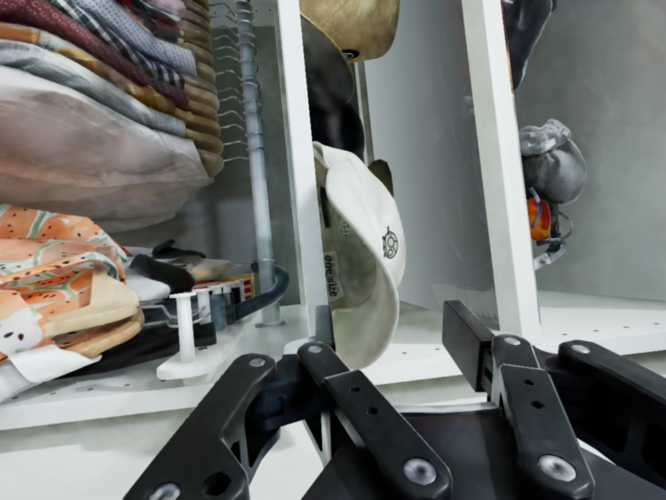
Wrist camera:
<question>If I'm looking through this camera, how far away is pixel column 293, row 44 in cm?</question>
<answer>33.5</answer>
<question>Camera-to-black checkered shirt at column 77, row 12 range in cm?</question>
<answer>42.3</answer>
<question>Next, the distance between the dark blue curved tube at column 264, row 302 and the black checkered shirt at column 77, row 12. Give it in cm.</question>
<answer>41.7</answer>
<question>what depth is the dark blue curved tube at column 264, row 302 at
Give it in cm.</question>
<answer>52.7</answer>
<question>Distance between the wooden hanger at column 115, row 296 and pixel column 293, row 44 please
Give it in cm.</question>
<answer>30.3</answer>
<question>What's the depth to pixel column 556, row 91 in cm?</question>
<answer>65.8</answer>
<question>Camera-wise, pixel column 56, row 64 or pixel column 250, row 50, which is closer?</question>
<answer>pixel column 56, row 64</answer>
